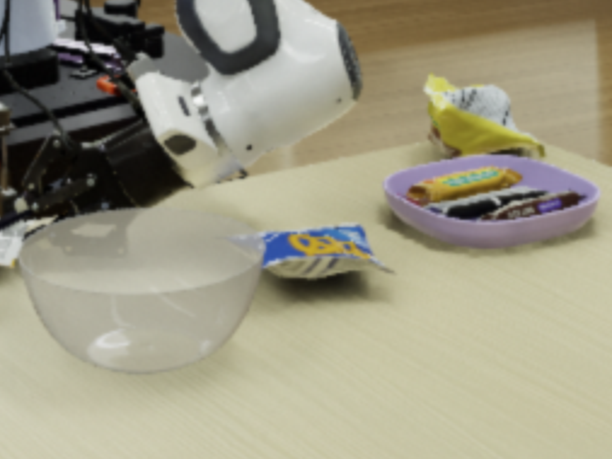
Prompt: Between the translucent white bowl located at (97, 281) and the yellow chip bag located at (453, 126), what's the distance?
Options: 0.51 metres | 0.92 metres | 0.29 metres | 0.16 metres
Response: 0.51 metres

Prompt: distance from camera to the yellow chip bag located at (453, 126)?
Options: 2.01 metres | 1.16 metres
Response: 2.01 metres

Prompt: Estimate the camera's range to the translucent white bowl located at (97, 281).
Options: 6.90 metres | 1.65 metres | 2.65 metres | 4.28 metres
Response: 1.65 metres

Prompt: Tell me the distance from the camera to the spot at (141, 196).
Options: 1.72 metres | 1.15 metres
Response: 1.72 metres

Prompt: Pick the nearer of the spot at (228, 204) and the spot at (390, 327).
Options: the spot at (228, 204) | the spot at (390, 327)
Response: the spot at (390, 327)

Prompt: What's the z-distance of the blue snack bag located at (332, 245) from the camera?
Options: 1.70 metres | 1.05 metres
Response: 1.70 metres

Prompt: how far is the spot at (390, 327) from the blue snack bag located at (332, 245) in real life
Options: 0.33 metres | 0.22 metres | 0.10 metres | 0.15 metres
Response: 0.10 metres

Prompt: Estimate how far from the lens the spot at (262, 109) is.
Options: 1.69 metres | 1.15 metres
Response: 1.69 metres

